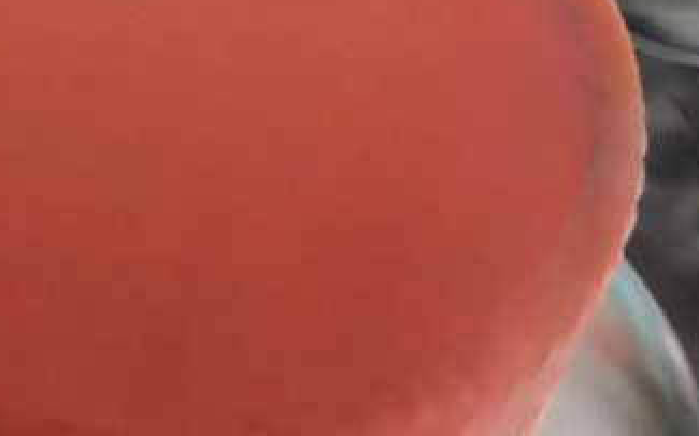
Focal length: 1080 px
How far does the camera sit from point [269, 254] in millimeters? Around 39 millimeters.
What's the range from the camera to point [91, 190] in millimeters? It's 40 millimeters away.
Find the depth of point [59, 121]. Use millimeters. Close to 42 millimeters.
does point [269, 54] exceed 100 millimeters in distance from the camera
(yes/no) No.
